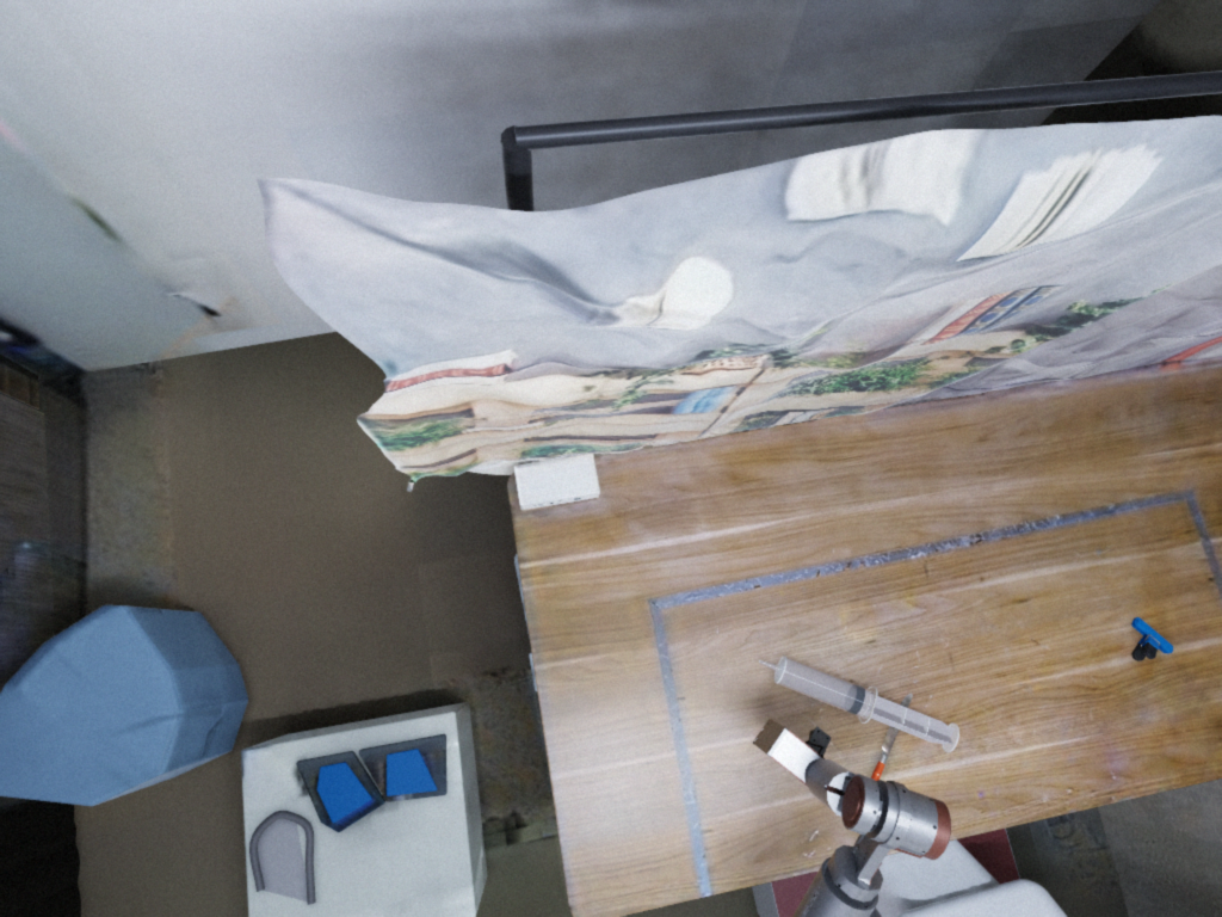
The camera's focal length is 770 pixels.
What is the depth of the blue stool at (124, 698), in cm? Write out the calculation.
Real size ≈ 39.8 cm
Endpoints: (124, 605), (124, 794)
Apparent size = 794 - 605 = 189 px
Distance = focal length · real size / apparent size = 770 · 39.8 / 189 = 162.1 cm
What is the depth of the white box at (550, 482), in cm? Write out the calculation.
Real size ≈ 14.0 cm
Endpoints: (516, 488), (597, 474)
Apparent size = √((597 - 516)² + (488 - 474)²) = 82 px
Distance = focal length · real size / apparent size = 770 · 14.0 / 82 = 131.5 cm
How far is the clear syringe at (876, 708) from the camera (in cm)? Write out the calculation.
Real size ≈ 32.0 cm
Endpoints: (778, 663), (956, 745)
Apparent size = √((956 - 778)² + (745 - 663)²) = 196 px
Distance = focal length · real size / apparent size = 770 · 32.0 / 196 = 125.7 cm
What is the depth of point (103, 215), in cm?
161.2
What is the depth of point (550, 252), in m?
0.592
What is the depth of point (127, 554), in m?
2.114
